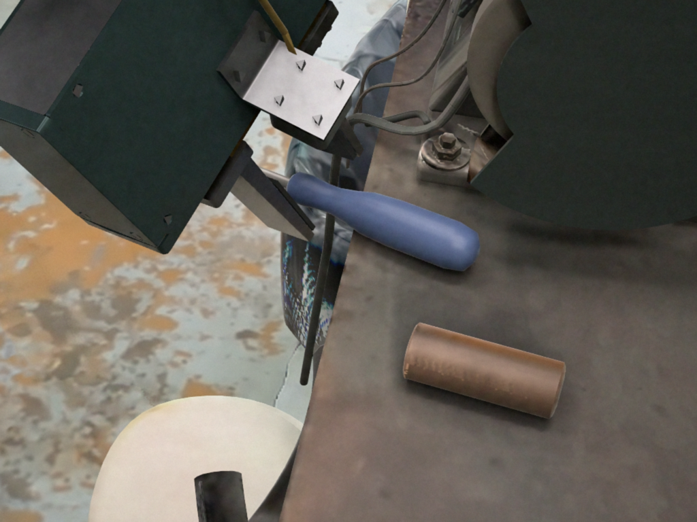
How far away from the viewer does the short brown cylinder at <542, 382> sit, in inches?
19.6 inches
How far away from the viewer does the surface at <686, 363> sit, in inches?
21.1 inches
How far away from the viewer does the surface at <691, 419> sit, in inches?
20.3 inches
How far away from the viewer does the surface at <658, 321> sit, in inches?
21.6 inches
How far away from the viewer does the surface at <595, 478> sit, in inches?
19.5 inches
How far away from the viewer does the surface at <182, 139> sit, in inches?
18.5 inches
